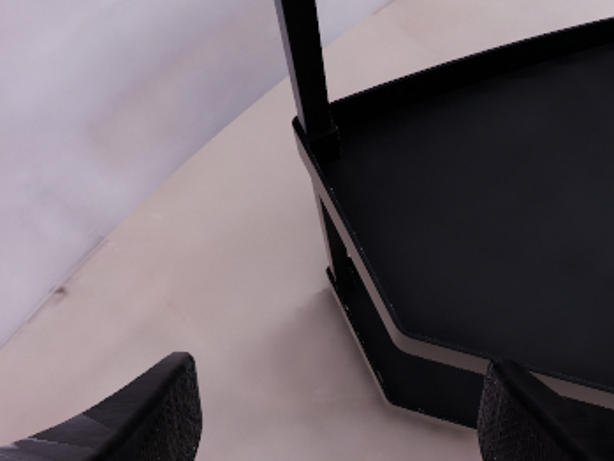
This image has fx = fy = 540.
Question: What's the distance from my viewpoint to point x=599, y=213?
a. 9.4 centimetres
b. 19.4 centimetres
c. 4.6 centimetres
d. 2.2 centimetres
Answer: b.

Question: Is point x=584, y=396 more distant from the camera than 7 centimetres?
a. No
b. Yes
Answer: b.

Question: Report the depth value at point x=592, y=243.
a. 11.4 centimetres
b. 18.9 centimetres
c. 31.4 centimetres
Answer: b.

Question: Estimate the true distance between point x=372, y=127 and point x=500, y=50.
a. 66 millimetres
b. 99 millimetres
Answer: a.

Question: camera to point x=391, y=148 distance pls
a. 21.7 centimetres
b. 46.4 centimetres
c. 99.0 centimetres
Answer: a.

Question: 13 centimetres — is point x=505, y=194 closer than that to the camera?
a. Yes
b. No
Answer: b.

